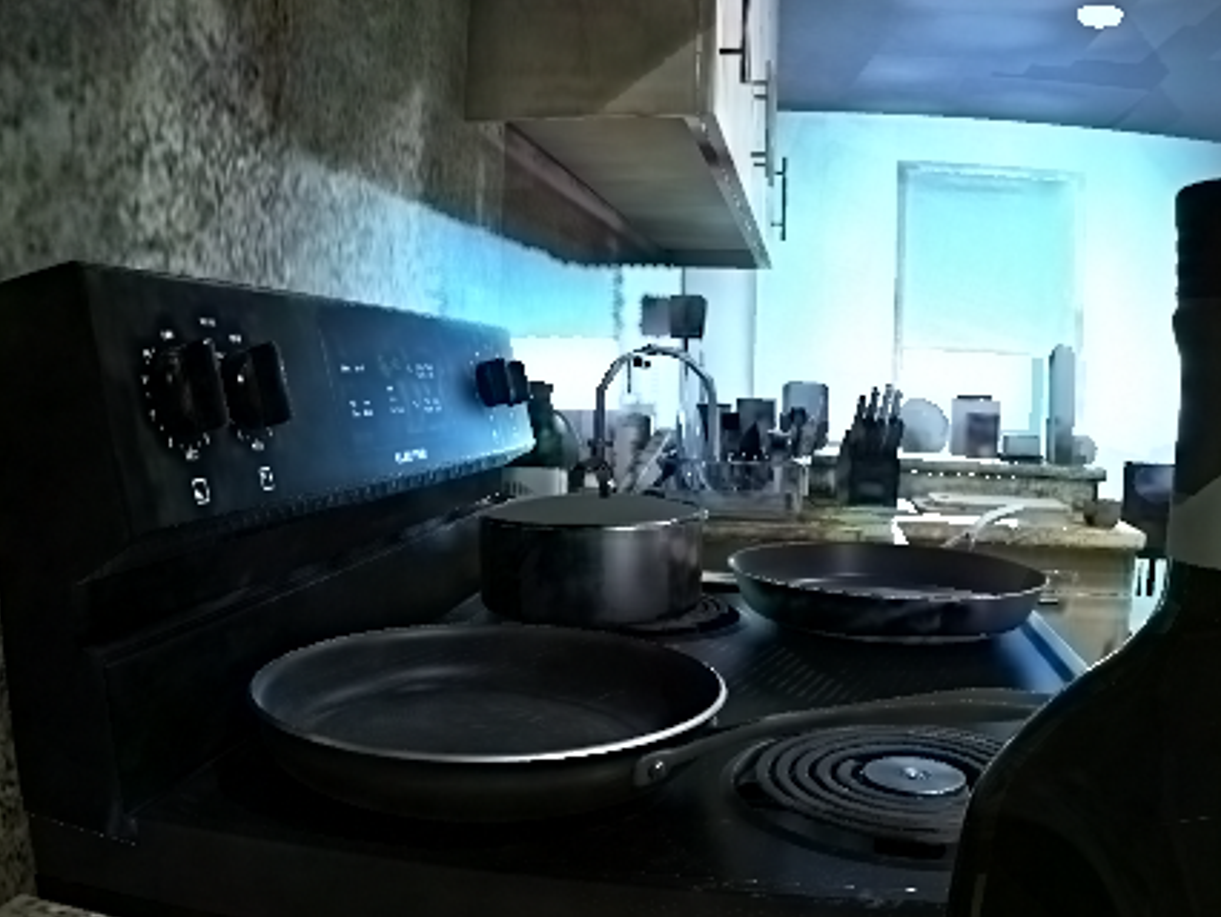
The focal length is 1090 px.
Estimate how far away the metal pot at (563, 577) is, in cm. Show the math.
Physical size ≈ 20.1 cm
Edge pixels: (482, 572), (702, 569)
Size in the image = √((702 - 482)² + (572 - 569)²) = 220 px
Distance = focal length · physical size / size in the image = 1090 · 20.1 / 220 = 99.6 cm
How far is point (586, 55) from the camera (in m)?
1.150
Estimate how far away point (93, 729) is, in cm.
48.7
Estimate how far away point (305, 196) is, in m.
0.821
